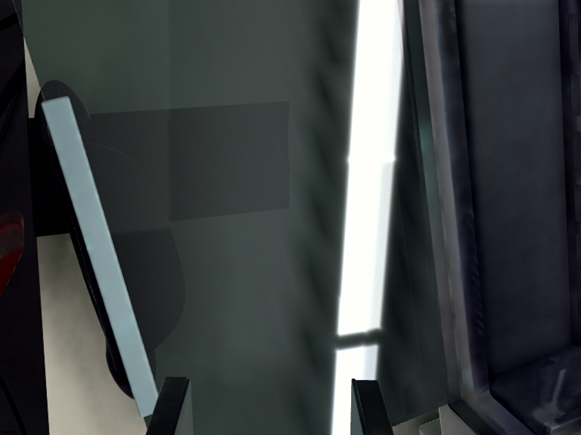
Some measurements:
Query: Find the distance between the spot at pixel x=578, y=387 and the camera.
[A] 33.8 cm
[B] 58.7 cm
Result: [A]
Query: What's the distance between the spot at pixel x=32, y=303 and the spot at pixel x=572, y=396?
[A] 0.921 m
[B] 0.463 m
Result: [A]
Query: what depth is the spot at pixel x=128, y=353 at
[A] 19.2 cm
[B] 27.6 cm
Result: [B]
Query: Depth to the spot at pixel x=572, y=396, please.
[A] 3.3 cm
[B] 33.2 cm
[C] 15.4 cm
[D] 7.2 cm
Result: [B]
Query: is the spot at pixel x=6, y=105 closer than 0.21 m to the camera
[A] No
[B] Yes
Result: [A]
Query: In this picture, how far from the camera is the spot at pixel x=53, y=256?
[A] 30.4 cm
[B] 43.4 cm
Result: [A]
